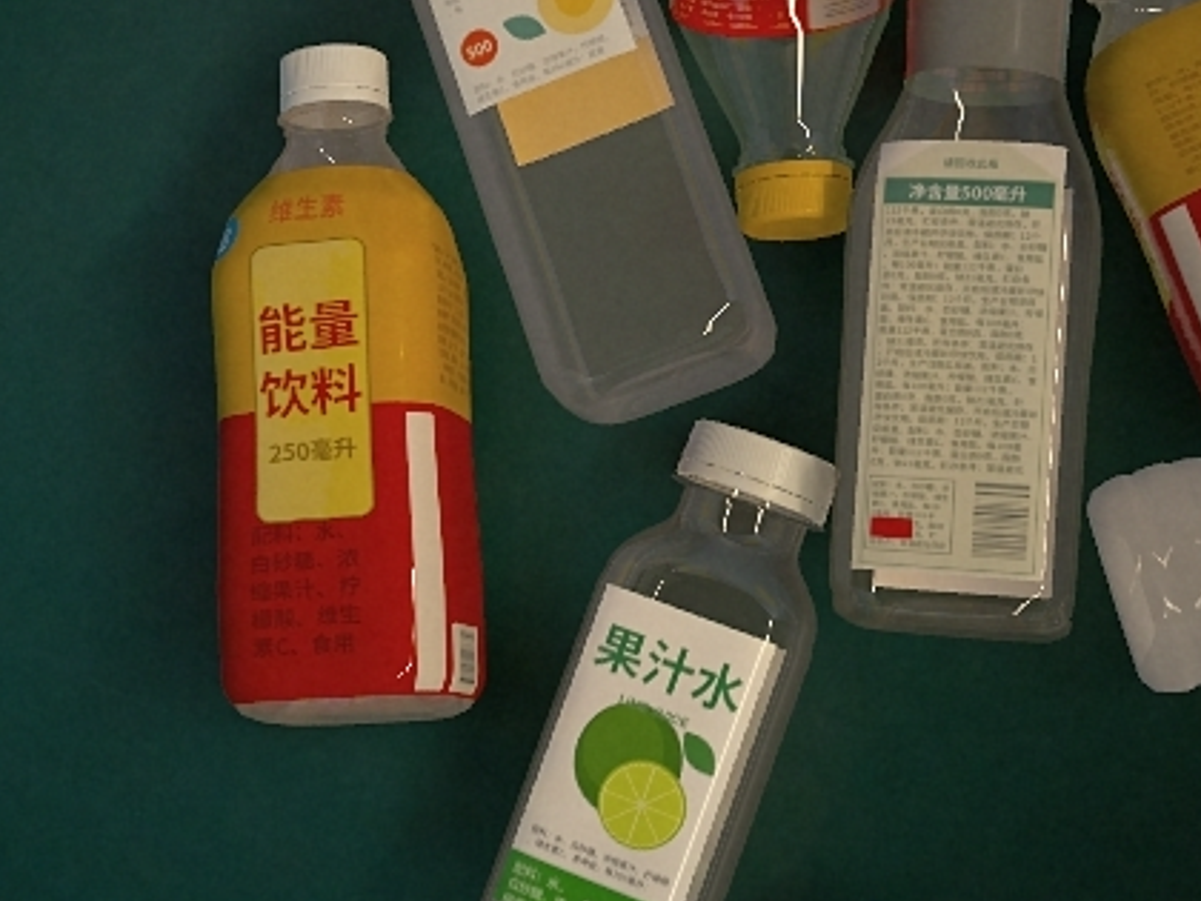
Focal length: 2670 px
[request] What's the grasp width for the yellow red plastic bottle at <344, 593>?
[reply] 6.8 centimetres
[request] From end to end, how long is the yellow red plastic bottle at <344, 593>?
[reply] 16.9 centimetres
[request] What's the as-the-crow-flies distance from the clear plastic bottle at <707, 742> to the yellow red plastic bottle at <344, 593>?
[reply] 9.9 centimetres
